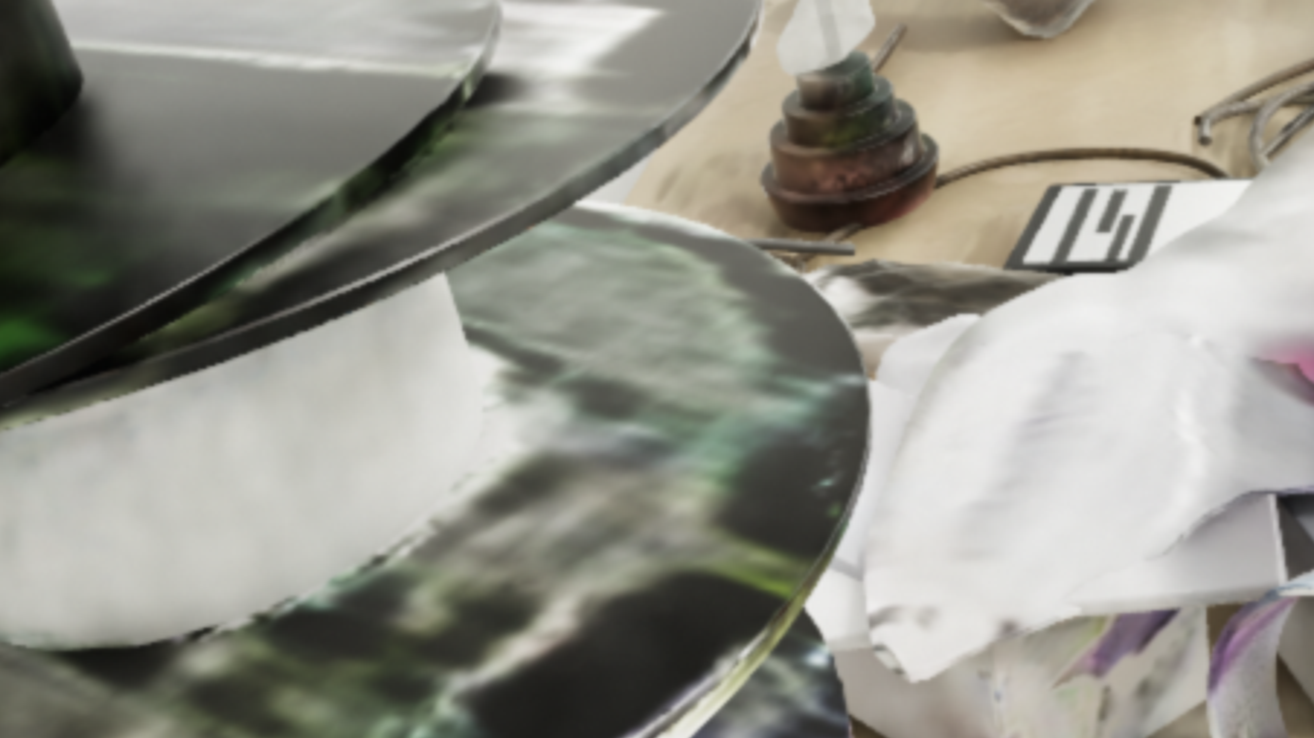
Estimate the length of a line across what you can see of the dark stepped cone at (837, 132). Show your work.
Real span ≈ 11.6 cm
Endpoints: (793, 14), (872, 226)
Span in pixels = sqrt((872 - 793)^2 + (226 - 14)^2) = 226 px
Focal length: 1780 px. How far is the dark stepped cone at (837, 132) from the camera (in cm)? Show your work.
Distance = focal length * real span / span in pixels = 1780 * 11.6 / 226 = 91.4 cm
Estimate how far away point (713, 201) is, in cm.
101.4
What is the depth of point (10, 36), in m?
0.227
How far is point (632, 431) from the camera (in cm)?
27.3
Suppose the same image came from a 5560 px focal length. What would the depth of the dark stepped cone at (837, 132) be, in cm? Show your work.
Distance = focal length * real span / span in pixels = 5560 * 11.6 / 226 = 285.4 cm
